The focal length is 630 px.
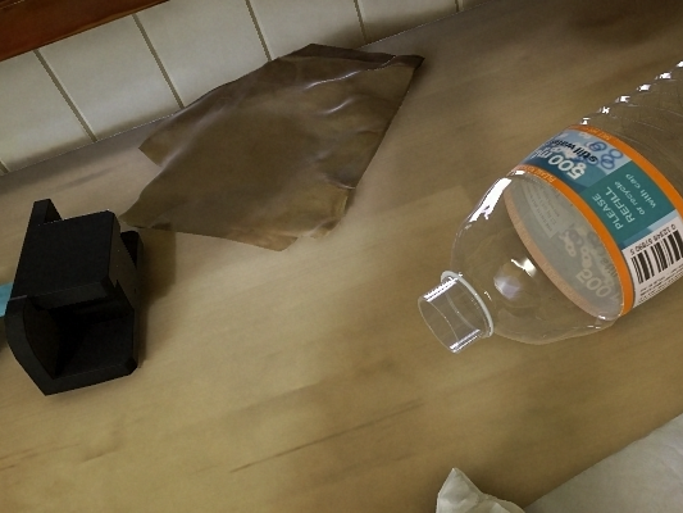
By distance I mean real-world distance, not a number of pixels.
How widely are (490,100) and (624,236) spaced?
6.98 inches

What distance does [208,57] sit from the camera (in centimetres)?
51.6

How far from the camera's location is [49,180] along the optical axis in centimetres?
46.3

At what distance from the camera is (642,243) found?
232 mm

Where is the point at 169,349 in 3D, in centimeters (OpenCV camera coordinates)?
(-8.5, 4.6, 31.4)

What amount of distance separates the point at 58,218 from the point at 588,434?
28.9 centimetres

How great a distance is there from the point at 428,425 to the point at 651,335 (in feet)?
0.31

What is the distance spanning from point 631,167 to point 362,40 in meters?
0.34

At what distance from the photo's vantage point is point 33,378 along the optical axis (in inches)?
11.68

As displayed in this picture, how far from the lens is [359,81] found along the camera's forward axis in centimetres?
42.0

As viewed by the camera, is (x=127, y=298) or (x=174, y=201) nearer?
(x=127, y=298)

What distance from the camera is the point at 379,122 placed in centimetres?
39.6

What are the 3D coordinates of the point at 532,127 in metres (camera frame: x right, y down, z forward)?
(0.107, -0.073, 0.356)

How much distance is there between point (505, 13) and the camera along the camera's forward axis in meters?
0.45

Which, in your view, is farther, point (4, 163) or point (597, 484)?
point (4, 163)

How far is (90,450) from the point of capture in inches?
11.17

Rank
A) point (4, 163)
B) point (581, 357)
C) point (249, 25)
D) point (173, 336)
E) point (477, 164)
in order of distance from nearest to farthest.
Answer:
point (581, 357), point (173, 336), point (477, 164), point (249, 25), point (4, 163)

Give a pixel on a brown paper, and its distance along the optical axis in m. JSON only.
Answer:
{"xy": [304, 163], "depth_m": 0.385}
